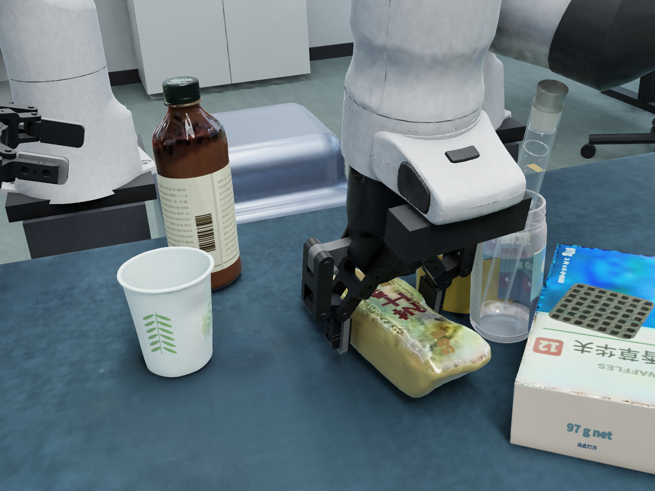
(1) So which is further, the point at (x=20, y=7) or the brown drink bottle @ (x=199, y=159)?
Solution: the point at (x=20, y=7)
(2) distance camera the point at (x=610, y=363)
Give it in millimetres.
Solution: about 500 mm
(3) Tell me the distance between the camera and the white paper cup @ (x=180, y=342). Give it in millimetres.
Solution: about 579 mm
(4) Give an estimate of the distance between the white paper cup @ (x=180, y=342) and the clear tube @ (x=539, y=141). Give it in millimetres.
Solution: about 300 mm
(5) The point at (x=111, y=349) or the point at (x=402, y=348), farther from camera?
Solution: the point at (x=111, y=349)
